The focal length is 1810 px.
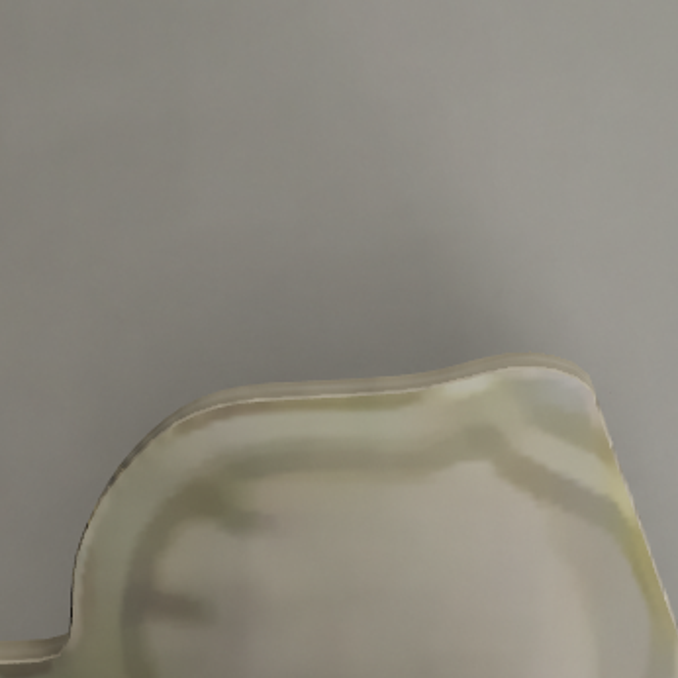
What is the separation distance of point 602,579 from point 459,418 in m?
0.013

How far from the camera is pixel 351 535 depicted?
10.4cm

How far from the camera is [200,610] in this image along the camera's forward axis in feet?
0.346

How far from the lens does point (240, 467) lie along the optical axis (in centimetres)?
10.3

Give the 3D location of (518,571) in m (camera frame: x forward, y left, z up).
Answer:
(0.104, -0.010, -0.013)

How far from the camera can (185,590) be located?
0.345ft

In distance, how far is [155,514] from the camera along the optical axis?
104 millimetres

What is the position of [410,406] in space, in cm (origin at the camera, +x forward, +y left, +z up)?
(10.1, -0.4, -0.4)

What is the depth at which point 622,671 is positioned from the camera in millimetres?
105

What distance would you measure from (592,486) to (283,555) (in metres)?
0.018

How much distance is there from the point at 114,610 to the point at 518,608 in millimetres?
23

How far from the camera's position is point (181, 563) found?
10.5 cm

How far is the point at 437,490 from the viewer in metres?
0.103

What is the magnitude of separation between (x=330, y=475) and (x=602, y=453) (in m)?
0.015

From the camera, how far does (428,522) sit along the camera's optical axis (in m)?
0.103

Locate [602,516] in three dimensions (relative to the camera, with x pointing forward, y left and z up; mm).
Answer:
(102, -15, -10)
